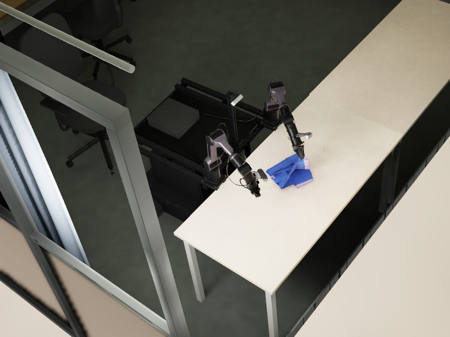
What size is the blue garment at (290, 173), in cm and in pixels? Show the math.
Real size: about 23.9 cm
Endpoints: (275, 182), (309, 164)
Size in the image = sqrt((309 - 275)^2 + (182 - 164)^2) = 38 px
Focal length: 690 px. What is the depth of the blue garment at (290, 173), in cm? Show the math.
Distance from the camera = focal length * real size / size in the image = 690 * 23.9 / 38 = 434.0 cm
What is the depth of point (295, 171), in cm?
418.1
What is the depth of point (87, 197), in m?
5.20
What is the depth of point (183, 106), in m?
4.58
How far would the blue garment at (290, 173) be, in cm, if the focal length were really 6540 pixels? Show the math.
Distance from the camera = focal length * real size / size in the image = 6540 * 23.9 / 38 = 4113.3 cm
